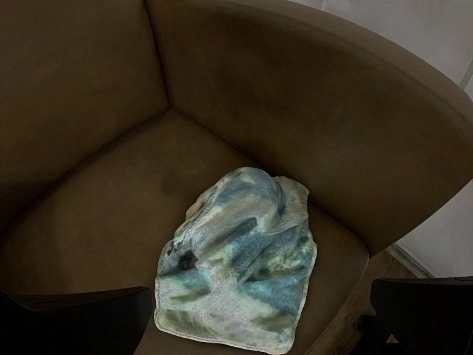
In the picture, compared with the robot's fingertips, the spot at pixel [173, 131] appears higher.
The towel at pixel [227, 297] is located 7.0 inches from the end effector's fingertips.
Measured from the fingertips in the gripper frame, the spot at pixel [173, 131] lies 5.4 inches to the left, 7.2 inches up and 14.2 inches forward.
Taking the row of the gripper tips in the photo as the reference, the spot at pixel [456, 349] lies below it.
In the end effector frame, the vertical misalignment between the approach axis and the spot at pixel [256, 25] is 9.5 inches up.
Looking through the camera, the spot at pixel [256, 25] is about 9.3 inches away.
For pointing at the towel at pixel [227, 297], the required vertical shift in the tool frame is down.
